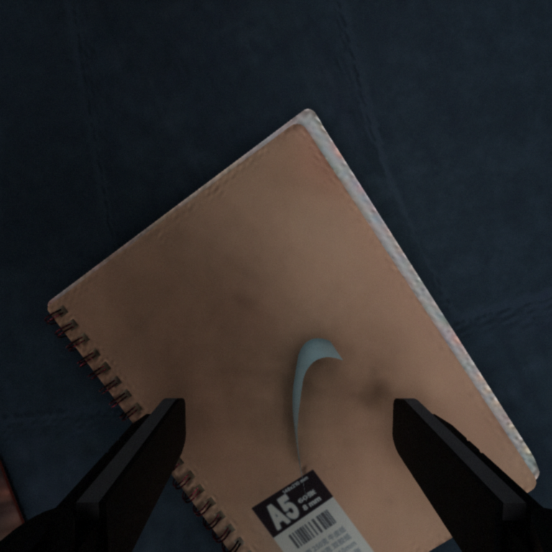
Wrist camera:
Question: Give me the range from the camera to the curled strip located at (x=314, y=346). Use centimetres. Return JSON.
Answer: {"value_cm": 8.6}

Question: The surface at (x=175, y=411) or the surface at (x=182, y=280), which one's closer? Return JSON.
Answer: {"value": "surface at (x=175, y=411)"}

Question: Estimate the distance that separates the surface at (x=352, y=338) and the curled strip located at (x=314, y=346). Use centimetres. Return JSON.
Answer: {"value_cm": 2.1}

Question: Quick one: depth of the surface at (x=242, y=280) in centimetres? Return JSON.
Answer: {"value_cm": 9.3}

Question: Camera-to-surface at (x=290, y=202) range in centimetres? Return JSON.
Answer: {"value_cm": 9.1}

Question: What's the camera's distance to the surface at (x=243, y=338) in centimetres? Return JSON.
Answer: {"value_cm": 9.4}

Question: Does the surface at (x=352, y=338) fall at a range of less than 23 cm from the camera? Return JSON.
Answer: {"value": true}

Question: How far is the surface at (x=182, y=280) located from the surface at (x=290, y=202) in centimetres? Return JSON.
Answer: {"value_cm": 6.2}

